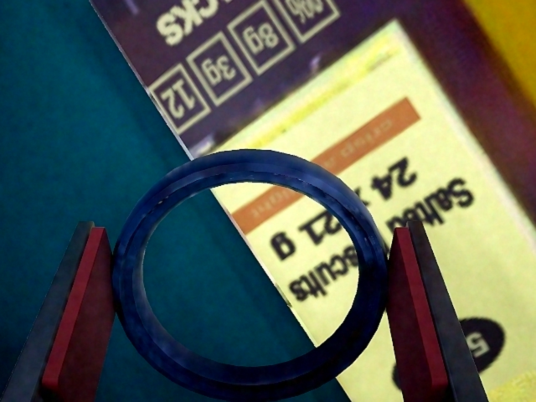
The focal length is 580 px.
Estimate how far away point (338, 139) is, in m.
0.201
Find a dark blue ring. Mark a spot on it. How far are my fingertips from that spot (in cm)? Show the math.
Where the fingertips would meet: pixel (250, 259), depth ≈ 14.4 cm
Dark blue ring: pixel (300, 373), depth ≈ 15.3 cm
Ahead = object depth − fingertip depth = 15.3 − 14.4 = 0.9 cm
Right of the fingertips ≈ 1.3 cm
Down from the fingertips ≈ 3.1 cm
Distance = √(ahead² + right² + down²) = √(0.9² + 1.3² + 3.1²) = 3.5 cm
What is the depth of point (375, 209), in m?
0.201
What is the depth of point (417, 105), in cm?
19.5
